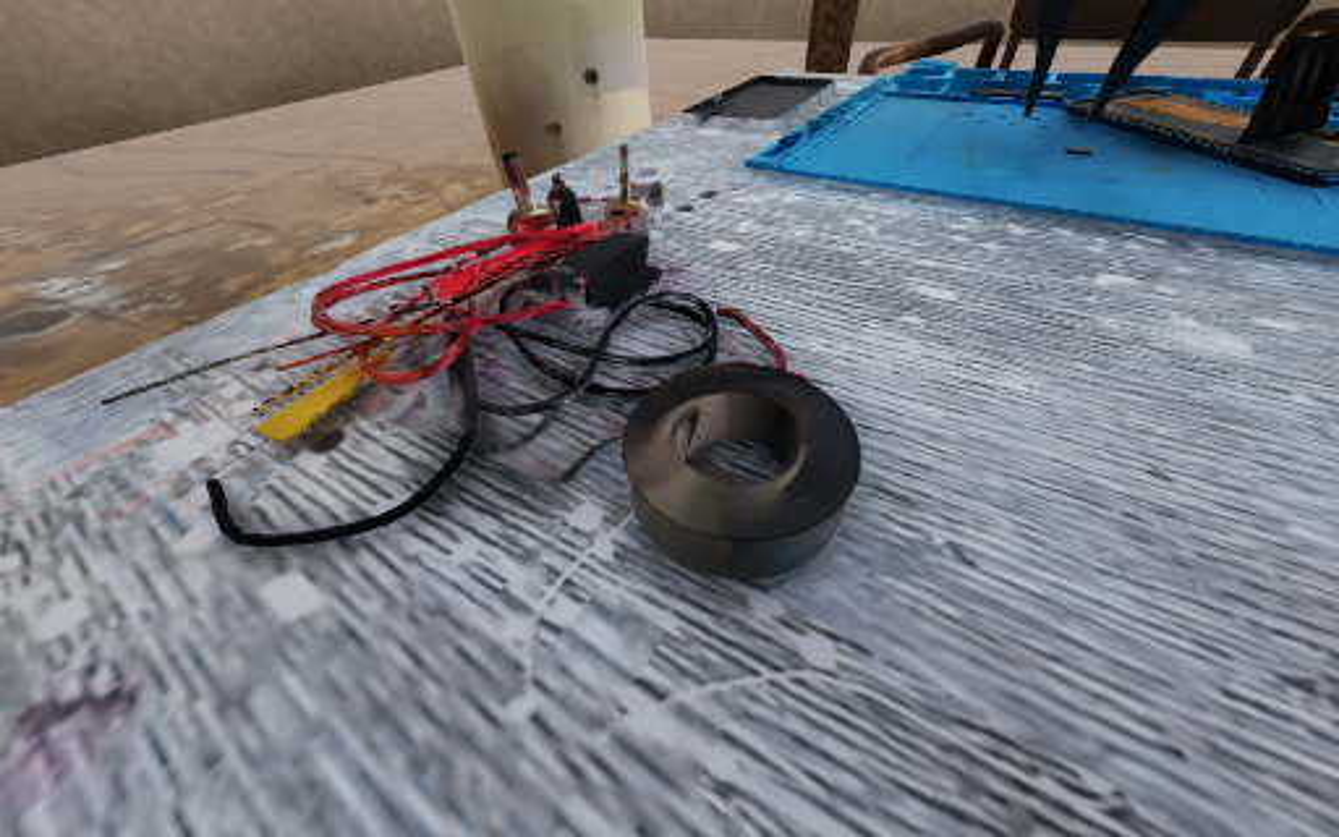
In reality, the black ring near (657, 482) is 6 centimeters wide.
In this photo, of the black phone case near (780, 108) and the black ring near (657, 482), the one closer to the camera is the black ring.
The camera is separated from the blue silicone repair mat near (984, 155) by 30 centimeters.
